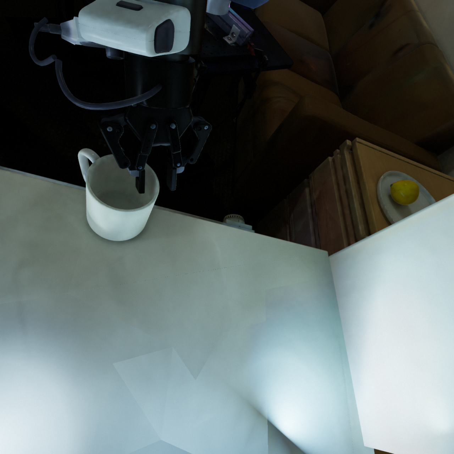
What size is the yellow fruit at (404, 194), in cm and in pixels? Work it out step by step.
Real size ≈ 7.3 cm
Edges: (404, 179), (404, 204)
Apparent size = 204 − 179 = 25 px
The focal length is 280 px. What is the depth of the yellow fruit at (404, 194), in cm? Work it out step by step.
Distance = focal length × real size ÷ apparent size = 280 × 7.3 ÷ 25 = 81.8 cm
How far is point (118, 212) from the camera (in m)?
0.359
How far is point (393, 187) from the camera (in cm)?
84.2
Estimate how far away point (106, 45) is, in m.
0.234
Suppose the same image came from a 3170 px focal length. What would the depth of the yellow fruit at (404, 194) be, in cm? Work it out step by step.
Distance = focal length × real size ÷ apparent size = 3170 × 7.3 ÷ 25 = 925.6 cm
